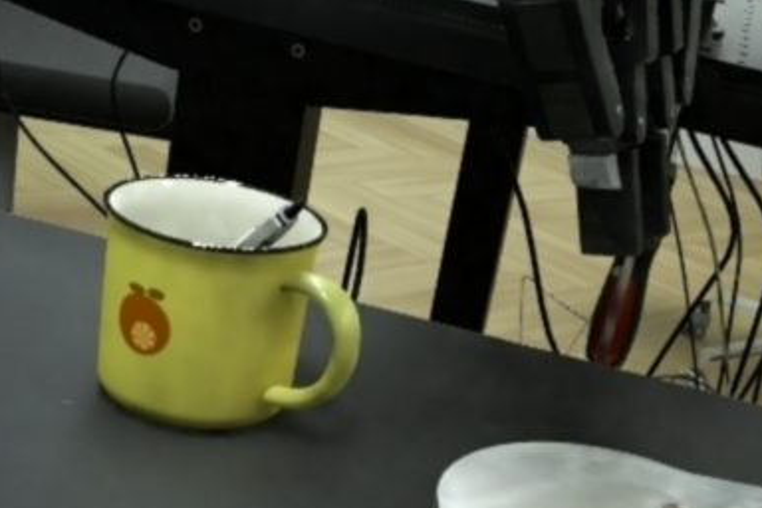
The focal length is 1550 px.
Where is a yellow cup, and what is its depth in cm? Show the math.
Position in the image: (207, 320)
Edges: (103, 298), (354, 307)
Apparent size = √((354 − 103)² + (307 − 298)²) = 251 px
Physical size ≈ 10.8 cm
Distance from the camera = focal length × physical size ÷ apparent size = 1550 × 10.8 ÷ 251 = 66.7 cm
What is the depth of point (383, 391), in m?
0.74
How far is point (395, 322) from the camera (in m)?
0.83
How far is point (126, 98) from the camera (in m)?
2.15
